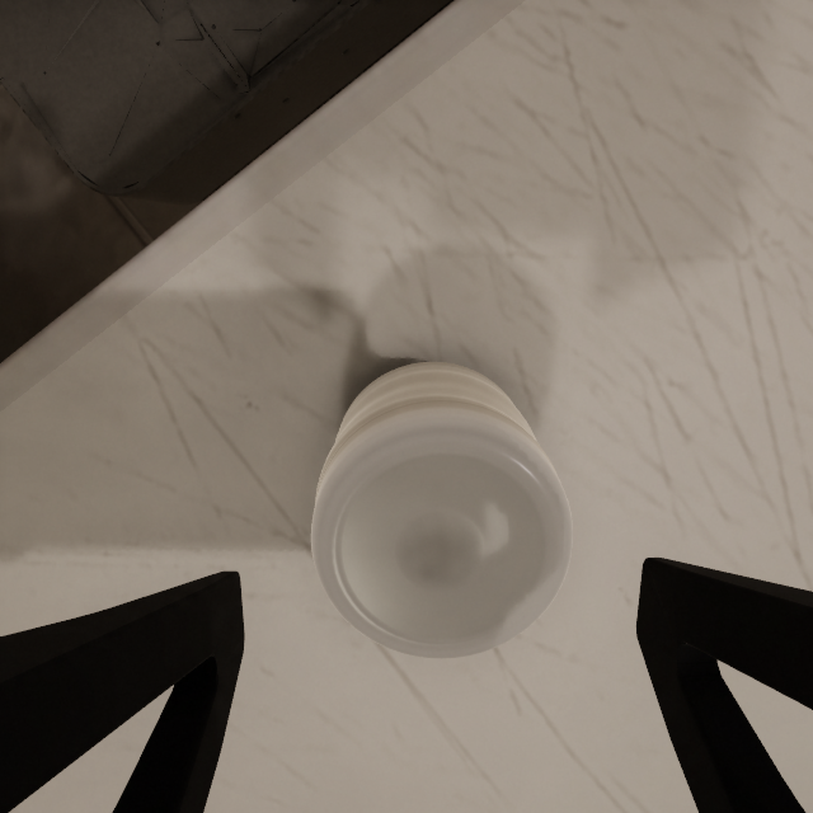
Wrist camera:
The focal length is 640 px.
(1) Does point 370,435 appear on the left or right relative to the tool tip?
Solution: Left
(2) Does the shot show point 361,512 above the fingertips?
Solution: Yes
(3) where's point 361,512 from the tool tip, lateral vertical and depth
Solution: 1.4 centimetres to the left / 0.7 centimetres up / 2.0 centimetres forward
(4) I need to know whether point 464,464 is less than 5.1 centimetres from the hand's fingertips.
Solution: Yes
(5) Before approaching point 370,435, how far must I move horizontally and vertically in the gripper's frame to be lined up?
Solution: 1.2 centimetres to the left / 2.1 centimetres up
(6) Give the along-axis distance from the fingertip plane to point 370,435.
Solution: 2.5 centimetres
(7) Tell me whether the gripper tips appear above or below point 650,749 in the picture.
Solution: Above
